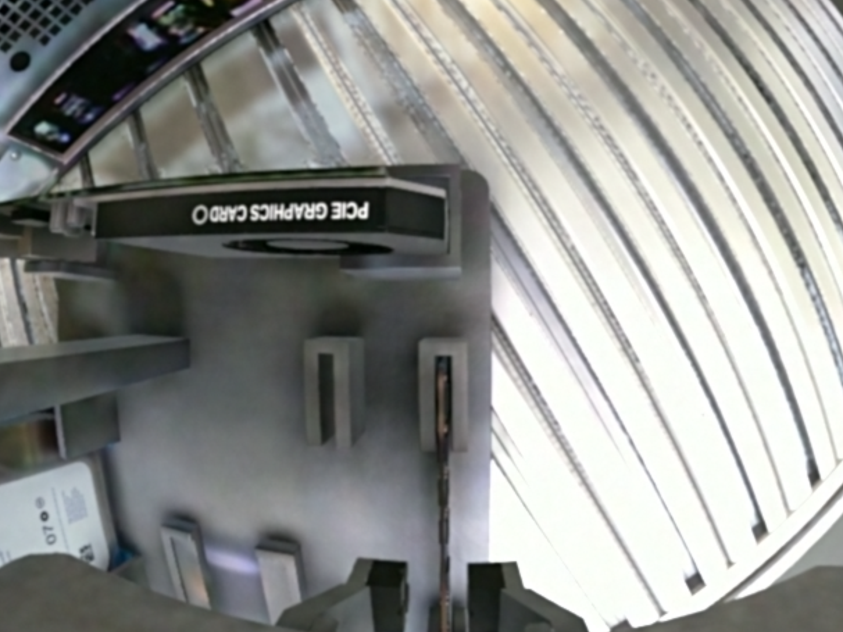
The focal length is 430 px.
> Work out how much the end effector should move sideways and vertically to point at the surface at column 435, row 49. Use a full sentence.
For the TCP to aim directly at the surface at column 435, row 49, the required in-plane correction is 3 millimetres left and 192 millimetres up.
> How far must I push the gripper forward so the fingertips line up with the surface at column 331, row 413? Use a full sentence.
The gripper's remaining advance to be level with the surface at column 331, row 413 is 25 millimetres.
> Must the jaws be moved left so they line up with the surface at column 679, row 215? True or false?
False.
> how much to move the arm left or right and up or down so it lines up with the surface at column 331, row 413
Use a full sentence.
The gripper is lined up with the surface at column 331, row 413 once it moves 37 millimetres left and 46 millimetres up.
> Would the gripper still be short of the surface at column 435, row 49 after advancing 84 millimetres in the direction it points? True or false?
False.
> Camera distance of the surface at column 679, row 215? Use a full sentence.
The z-distance from the camera to the surface at column 679, row 215 is 161 millimetres.
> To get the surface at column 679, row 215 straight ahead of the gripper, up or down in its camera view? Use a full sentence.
Pointing the TCP at the surface at column 679, row 215 means moving it in the image up.
